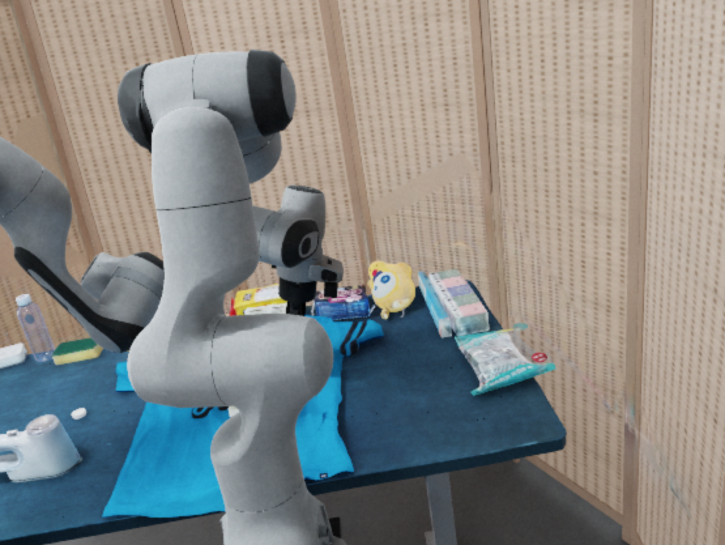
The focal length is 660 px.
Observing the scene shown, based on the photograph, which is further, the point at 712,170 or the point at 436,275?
the point at 436,275

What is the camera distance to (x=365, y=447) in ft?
3.83

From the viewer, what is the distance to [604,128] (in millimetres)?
1491

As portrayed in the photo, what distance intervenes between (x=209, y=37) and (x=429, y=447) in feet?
5.08

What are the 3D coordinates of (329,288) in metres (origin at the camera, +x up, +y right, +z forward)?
(-0.031, -0.063, 1.270)

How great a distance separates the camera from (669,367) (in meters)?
1.42

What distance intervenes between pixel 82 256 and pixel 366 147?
3.654ft

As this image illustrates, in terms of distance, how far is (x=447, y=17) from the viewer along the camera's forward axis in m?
1.77

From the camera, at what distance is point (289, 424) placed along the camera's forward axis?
80.5cm

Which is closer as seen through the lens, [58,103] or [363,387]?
[363,387]

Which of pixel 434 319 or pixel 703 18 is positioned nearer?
pixel 703 18

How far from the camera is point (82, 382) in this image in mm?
1542

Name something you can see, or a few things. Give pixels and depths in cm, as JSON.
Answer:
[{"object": "light blue flat box", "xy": [444, 328], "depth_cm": 147.8}, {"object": "yellow plush toy", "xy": [401, 292], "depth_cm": 159.3}, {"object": "white power strip", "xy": [16, 352], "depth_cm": 168.3}, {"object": "white steamer", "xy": [42, 454], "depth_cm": 120.2}]

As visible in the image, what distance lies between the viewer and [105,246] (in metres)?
2.42

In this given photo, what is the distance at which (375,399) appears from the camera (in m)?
1.30

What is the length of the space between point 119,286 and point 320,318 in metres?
0.59

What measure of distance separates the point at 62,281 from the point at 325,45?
1285mm

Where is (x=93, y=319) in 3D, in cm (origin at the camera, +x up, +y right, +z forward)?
(-7.8, -44.3, 108.7)
